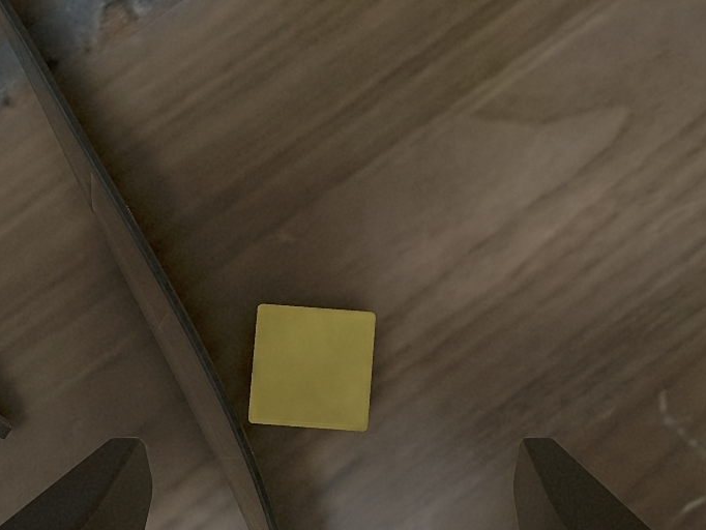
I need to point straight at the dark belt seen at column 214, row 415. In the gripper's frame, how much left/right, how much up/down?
Left: 3 centimetres and down: 3 centimetres

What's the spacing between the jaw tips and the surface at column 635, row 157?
12 centimetres

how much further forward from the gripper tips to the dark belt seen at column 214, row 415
5 centimetres

